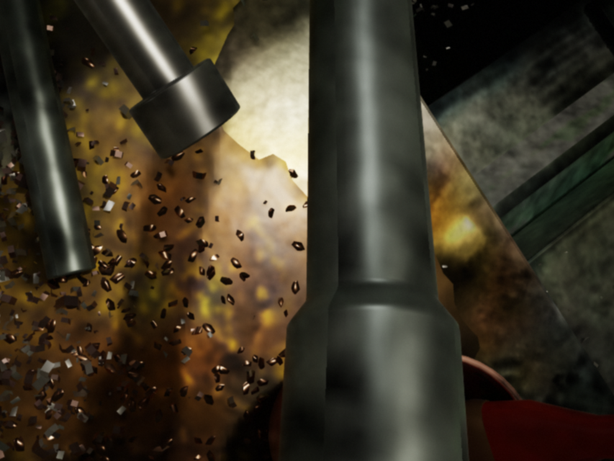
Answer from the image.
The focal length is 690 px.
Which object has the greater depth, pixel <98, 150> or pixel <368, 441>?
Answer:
I think pixel <98, 150>.
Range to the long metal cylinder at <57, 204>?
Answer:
Its depth is about 202 millimeters.
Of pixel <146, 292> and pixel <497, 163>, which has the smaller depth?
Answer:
Pixel <146, 292> is closer.
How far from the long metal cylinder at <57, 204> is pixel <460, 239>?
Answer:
135 millimeters or so.
